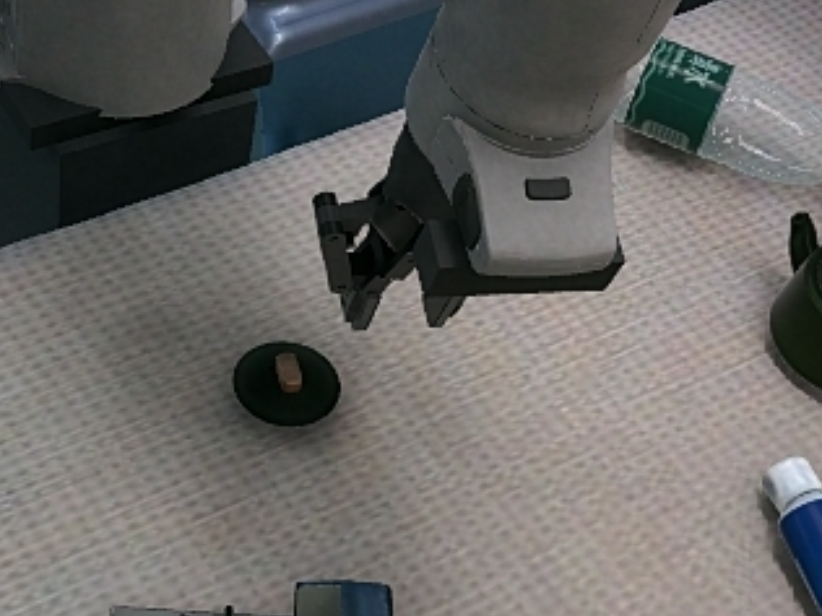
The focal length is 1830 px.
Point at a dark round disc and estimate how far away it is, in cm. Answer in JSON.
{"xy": [310, 393], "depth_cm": 102.2}
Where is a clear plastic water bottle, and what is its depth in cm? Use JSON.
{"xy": [758, 144], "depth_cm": 116.9}
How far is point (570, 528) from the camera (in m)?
1.015
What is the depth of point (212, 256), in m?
1.098
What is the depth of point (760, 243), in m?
1.175
